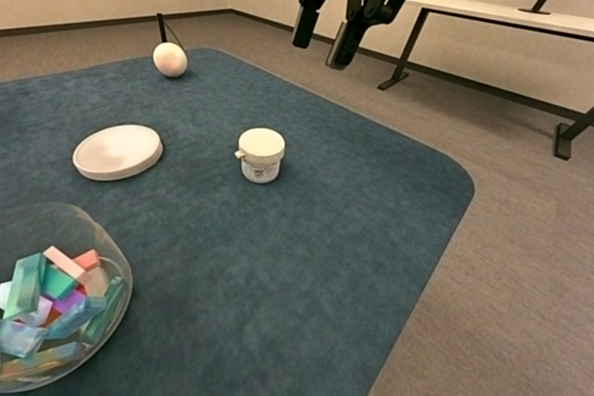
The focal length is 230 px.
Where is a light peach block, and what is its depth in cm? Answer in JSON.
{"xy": [59, 261], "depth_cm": 18.0}
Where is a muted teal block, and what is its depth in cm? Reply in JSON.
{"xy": [28, 280], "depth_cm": 16.2}
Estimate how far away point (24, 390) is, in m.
0.146
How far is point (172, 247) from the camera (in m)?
0.220
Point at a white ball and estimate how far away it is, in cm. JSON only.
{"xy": [172, 60], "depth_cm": 45.7}
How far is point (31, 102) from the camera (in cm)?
39.0
